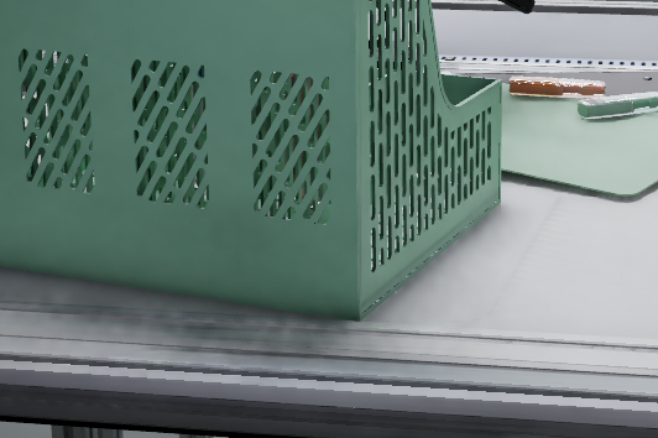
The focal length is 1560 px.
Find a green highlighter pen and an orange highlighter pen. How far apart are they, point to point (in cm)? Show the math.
Green highlighter pen: pixel (596, 110), depth ≈ 132.2 cm
Orange highlighter pen: pixel (552, 87), depth ≈ 138.4 cm
Gap in the image plane ≈ 3.9 cm
Depth gap = 138.4 - 132.2 = 6.2 cm
Straight-line distance = √(gap in the image plane² + depth gap²) = √(3.9² + 6.2²) = 7.3 cm
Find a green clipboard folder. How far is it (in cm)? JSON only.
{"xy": [598, 156], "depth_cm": 123.1}
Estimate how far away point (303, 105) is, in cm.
89.1
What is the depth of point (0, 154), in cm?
98.1
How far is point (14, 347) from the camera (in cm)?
87.9
